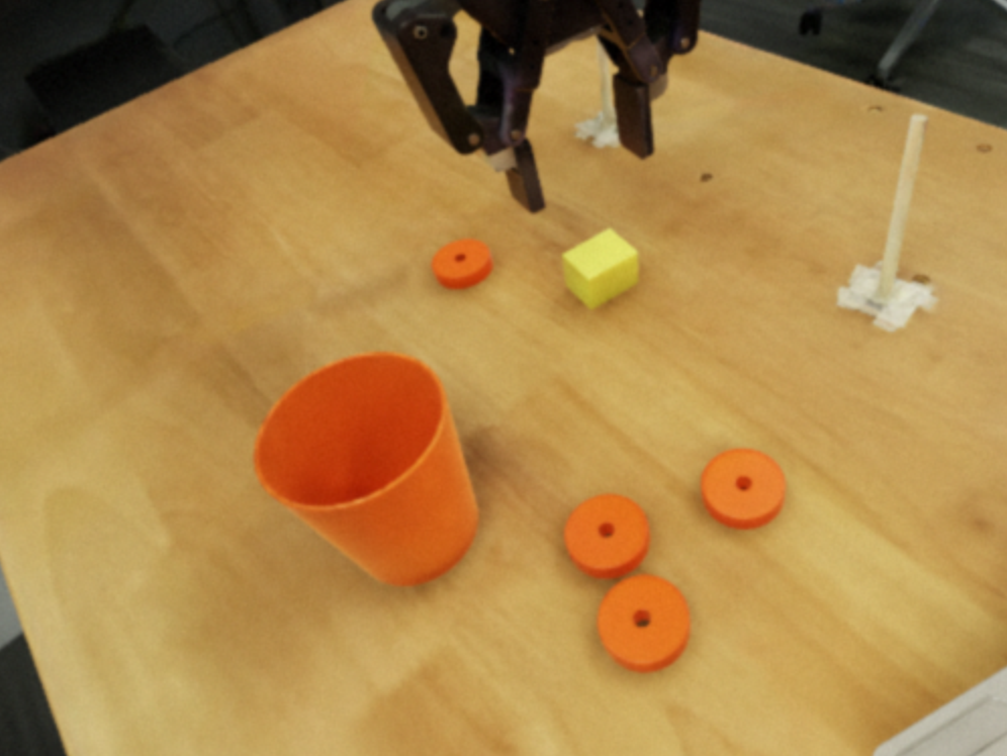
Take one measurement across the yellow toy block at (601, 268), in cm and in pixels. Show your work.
Real size ≈ 3.4 cm
Opposite edges: (586, 242), (616, 294)
Size in pixels = √((616 - 586)² + (294 - 242)²) = 60 px
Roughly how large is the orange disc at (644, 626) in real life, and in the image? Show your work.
Real size ≈ 3.7 cm
Opposite edges: (629, 578), (659, 669)
Size in pixels = √((659 - 629)² + (669 - 578)²) = 96 px
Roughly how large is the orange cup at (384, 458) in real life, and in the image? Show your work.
Real size ≈ 10.2 cm
Opposite edges: (292, 386), (477, 531)
Size in pixels = √((477 - 292)² + (531 - 386)²) = 235 px
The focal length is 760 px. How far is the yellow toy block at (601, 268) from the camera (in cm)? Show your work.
Depth = focal length × real size / size in pixels = 760 × 3.4 / 60 = 43.1 cm
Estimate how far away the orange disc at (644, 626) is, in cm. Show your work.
Depth = focal length × real size / size in pixels = 760 × 3.7 / 96 = 29.3 cm
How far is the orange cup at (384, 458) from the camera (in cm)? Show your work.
Depth = focal length × real size / size in pixels = 760 × 10.2 / 235 = 33.0 cm
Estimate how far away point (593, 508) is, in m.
0.341
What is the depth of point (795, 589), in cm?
31.4
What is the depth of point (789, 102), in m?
0.553
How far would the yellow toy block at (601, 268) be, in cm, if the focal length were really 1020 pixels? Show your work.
Depth = focal length × real size / size in pixels = 1020 × 3.4 / 60 = 57.8 cm
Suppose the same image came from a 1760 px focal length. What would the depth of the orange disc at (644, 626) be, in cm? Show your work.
Depth = focal length × real size / size in pixels = 1760 × 3.7 / 96 = 67.8 cm
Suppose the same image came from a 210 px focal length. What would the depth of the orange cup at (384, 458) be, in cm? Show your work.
Depth = focal length × real size / size in pixels = 210 × 10.2 / 235 = 9.1 cm
